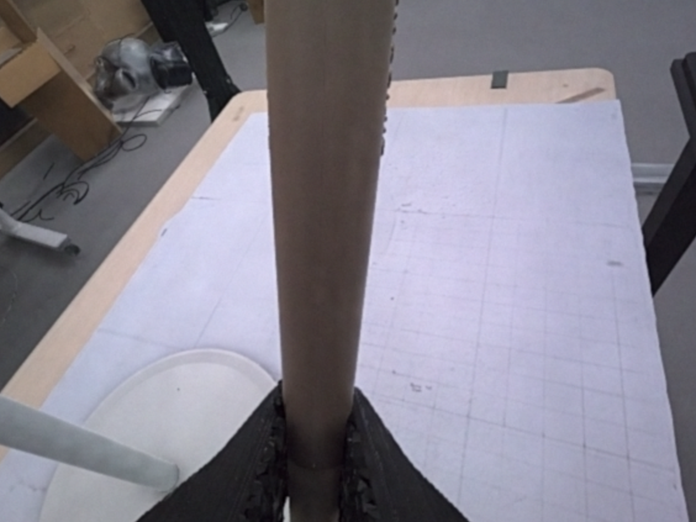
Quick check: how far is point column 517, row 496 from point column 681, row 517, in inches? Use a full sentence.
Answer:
Point column 517, row 496 and point column 681, row 517 are 3.3 inches apart.
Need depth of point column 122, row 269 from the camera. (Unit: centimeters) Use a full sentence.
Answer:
The range from the camera to point column 122, row 269 is 48.8 centimeters.
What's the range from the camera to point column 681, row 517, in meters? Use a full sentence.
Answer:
Point column 681, row 517 appears at a camera distance of 0.232 meters.
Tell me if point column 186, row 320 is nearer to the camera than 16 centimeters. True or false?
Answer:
false
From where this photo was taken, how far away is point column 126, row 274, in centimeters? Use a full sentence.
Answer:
From where the picture was taken, point column 126, row 274 is about 48.1 centimeters away.
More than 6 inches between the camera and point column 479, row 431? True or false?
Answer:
true
